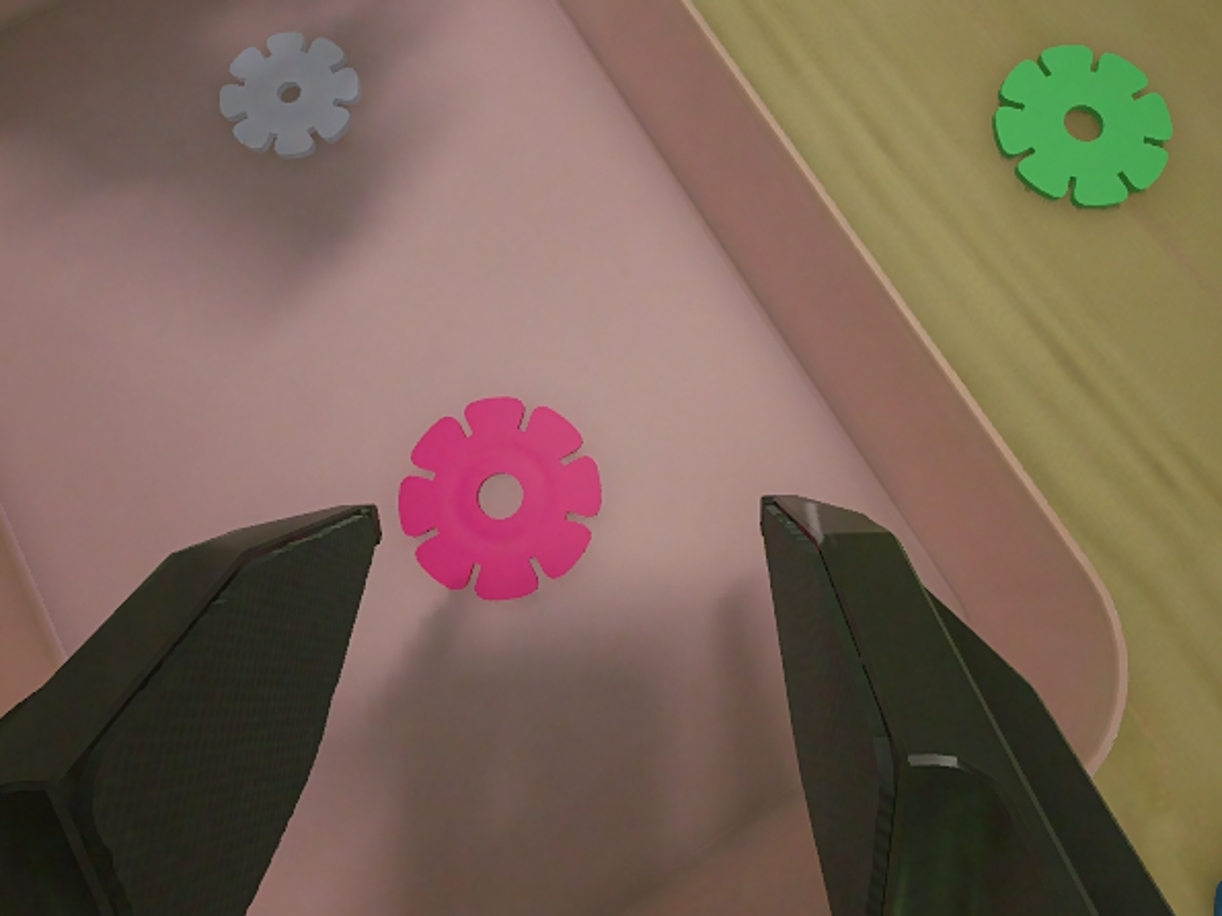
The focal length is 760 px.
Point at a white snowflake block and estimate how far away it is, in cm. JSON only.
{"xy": [325, 60], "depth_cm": 17.9}
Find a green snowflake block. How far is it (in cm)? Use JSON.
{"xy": [1112, 77], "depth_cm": 18.3}
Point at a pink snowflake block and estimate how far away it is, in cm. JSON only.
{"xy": [510, 563], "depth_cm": 15.5}
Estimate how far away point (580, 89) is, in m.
0.180
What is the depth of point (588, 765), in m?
0.149
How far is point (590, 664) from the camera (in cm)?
15.3
